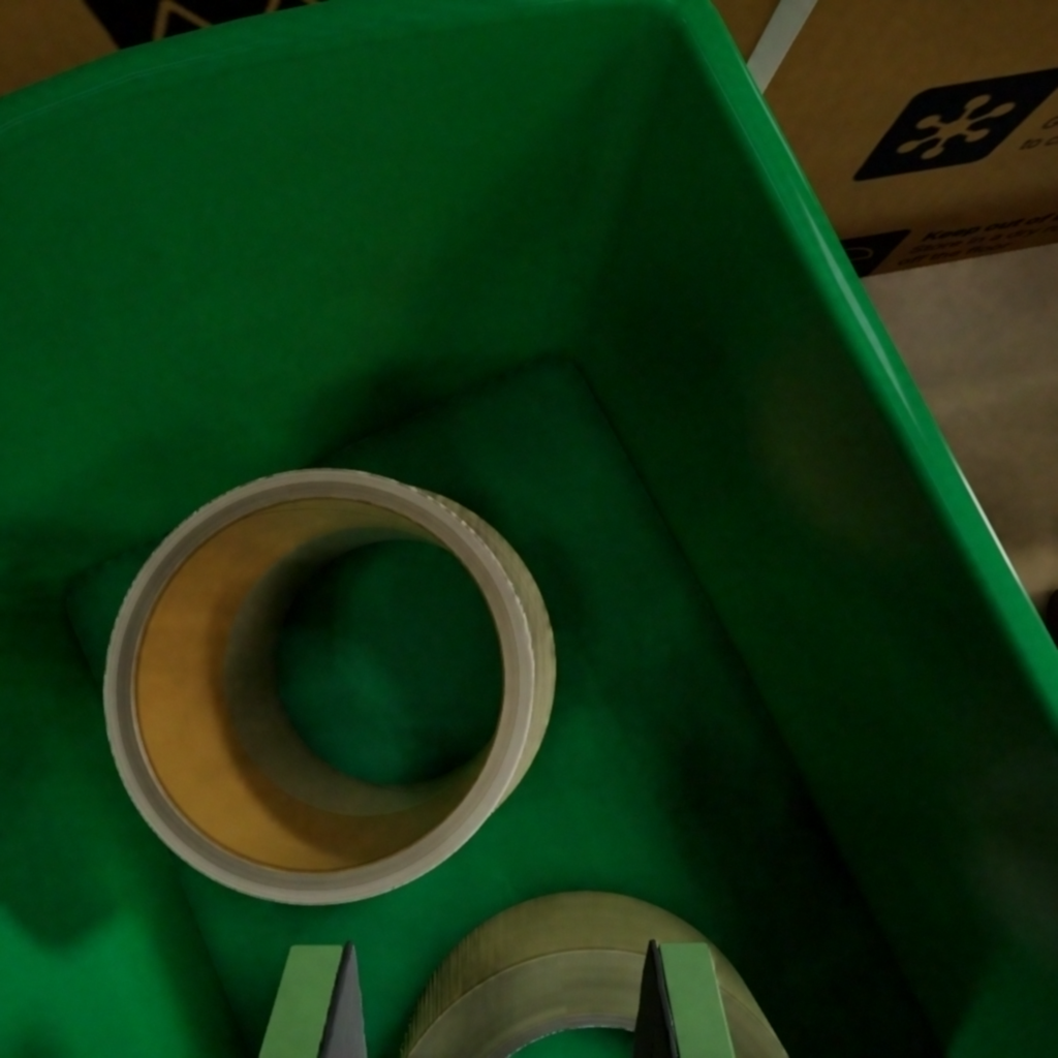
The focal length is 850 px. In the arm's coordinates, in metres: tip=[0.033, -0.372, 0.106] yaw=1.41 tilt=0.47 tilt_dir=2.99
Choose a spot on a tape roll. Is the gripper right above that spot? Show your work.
Tape roll: pixel (152, 665)
Going straight down, the gripper lands at: (517, 801)
Gap right in the image ~ -0.074 m
Gap up in the image ~ 0.046 m
Image right, in the arm's axes = (cos(yaw), sin(yaw)) = (cos(1.41), sin(1.41)) = (0.160, 0.987)
Image up, in the arm's axes = (-sin(yaw), cos(yaw)) = (-0.987, 0.160)
Move = gap right * image right + gap up * image up = -0.074 * (0.160, 0.987) + 0.046 * (-0.987, 0.160) = (-0.057, -0.066) m
Target = tip + move = (0.033, -0.372) + (-0.057, -0.066) = (-0.024, -0.438) m
Distance to move = sqrt((-0.057)**2 + (-0.066)**2) = 0.087 m
Lined up (within 0.02 m)? 0.087 >= 0.02, so no
